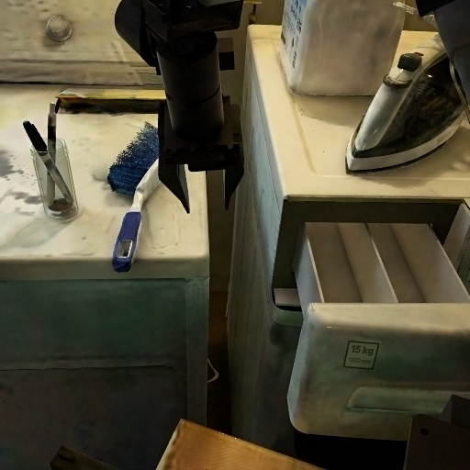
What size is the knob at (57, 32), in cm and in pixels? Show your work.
Real size ~ 4.6 cm
Edges: (55, 41), (63, 17)
Apparent size = sqrt((63 - 55)**2 + (41 - 17)**2) = 25 px
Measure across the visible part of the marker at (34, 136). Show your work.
Real size ~ 4.3 cm
Edges: (25, 120), (43, 151)
Apparent size = sqrt((43 - 25)**2 + (151 - 120)**2) = 36 px
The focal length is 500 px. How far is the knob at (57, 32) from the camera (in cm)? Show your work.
Distance = focal length * real size / apparent size = 500 * 4.6 / 25 = 92.0 cm
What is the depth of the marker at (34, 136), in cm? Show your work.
Distance = focal length * real size / apparent size = 500 * 4.3 / 36 = 59.7 cm
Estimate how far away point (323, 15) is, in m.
0.749
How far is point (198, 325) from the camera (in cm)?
71.4
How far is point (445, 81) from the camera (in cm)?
72.2
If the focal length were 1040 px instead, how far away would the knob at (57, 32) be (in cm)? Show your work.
Distance = focal length * real size / apparent size = 1040 * 4.6 / 25 = 191.4 cm
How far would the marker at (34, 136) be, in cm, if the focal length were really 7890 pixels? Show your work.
Distance = focal length * real size / apparent size = 7890 * 4.3 / 36 = 942.4 cm
